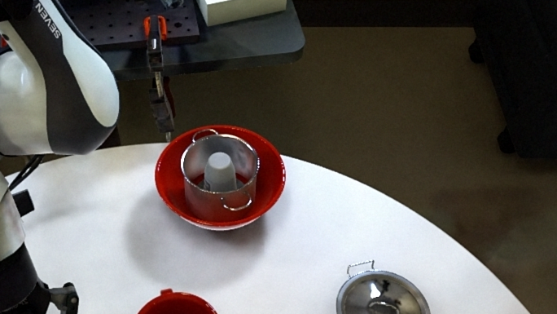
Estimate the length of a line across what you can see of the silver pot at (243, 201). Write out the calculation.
True span ≈ 8.9 cm
Edge pixels: (182, 172), (255, 181)
Span in pixels = √((255 − 182)² + (181 − 172)²) = 74 px
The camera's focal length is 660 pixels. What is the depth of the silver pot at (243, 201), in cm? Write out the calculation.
Distance = focal length × true span ÷ span in pixels = 660 × 8.9 ÷ 74 = 79.4 cm
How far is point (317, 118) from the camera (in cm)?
196.6
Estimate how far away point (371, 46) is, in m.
2.152
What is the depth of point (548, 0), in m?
1.603
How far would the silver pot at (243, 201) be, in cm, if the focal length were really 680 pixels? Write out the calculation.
Distance = focal length × true span ÷ span in pixels = 680 × 8.9 ÷ 74 = 81.8 cm
